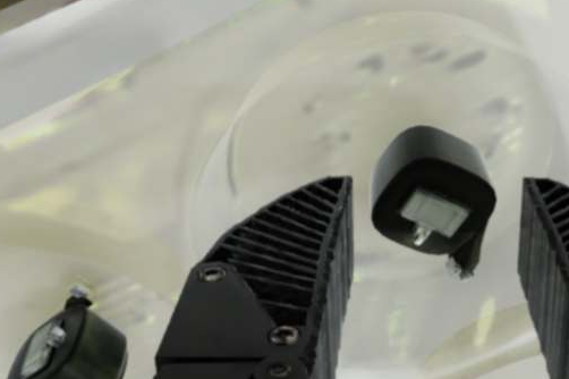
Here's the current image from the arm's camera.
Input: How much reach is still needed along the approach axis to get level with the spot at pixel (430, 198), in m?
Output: 0.012 m
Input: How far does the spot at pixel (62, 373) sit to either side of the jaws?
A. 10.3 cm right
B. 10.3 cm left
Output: B. 10.3 cm left
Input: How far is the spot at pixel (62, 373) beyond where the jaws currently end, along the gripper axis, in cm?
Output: 0.9 cm
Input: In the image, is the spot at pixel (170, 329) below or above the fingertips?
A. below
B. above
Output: A. below
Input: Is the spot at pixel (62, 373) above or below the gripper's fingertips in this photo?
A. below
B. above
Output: A. below
